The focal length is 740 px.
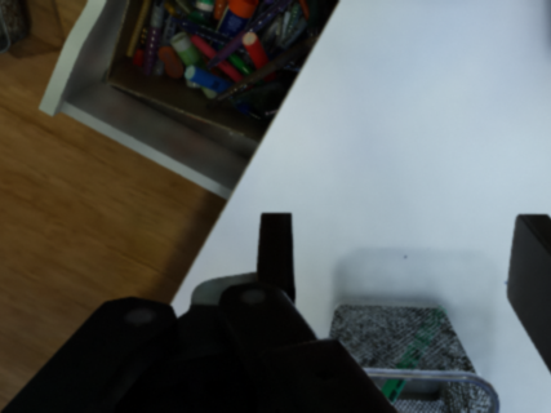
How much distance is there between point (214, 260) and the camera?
0.484 m

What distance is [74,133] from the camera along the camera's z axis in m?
1.245

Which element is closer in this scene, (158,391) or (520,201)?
(158,391)

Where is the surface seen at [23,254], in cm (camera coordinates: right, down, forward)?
(-45.6, 8.8, 133.5)

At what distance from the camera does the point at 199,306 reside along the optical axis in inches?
5.18

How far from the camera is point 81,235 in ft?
4.295

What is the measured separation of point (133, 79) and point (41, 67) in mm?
497

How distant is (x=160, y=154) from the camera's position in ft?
2.478

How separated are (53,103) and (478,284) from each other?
461mm

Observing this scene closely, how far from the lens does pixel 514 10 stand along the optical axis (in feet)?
1.352

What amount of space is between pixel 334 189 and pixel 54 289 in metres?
1.011

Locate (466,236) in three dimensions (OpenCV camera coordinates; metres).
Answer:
(0.118, 0.019, 0.460)

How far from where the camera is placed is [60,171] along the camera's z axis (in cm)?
127.1

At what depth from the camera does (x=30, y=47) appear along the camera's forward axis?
1.202 m

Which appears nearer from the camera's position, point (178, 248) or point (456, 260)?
point (456, 260)

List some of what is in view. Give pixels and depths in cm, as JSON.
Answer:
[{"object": "pencil", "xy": [141, 22], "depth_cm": 75.9}, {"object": "navy pen", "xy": [216, 36], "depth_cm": 75.5}, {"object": "purple pen", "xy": [261, 20], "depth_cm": 74.0}, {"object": "brown pen", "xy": [245, 80], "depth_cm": 75.9}, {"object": "grey mesh pen cup", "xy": [429, 385], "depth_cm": 49.5}]

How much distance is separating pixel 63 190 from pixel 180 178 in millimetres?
210

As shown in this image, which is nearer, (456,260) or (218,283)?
(218,283)
